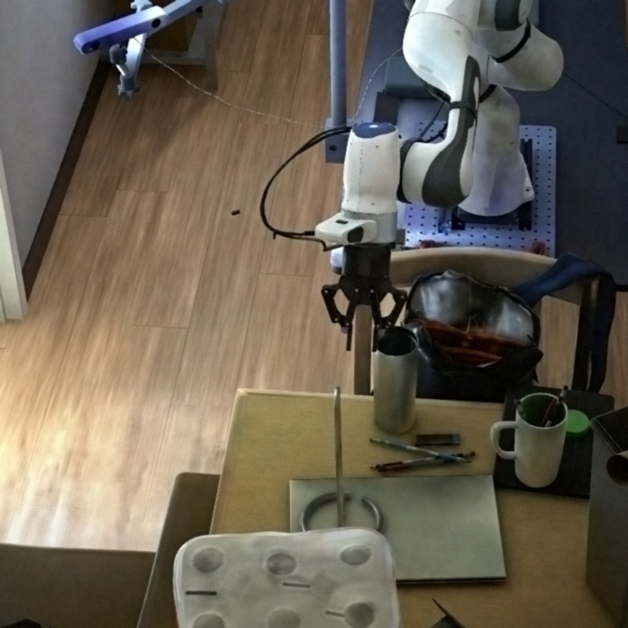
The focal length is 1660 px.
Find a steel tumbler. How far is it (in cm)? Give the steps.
Location: (394, 416)
Endpoints: (372, 379), (416, 379)
Apparent span = 416 - 372 = 44 px
Actual span: about 7.6 cm
Depth = focal length * actual span / apparent span = 1660 * 7.6 / 44 = 286.7 cm
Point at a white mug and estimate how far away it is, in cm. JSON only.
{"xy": [543, 461], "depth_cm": 276.7}
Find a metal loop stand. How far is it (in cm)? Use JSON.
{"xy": [340, 508], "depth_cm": 269.9}
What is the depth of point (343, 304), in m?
4.381
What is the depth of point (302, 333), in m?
4.299
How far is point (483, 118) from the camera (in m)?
3.173
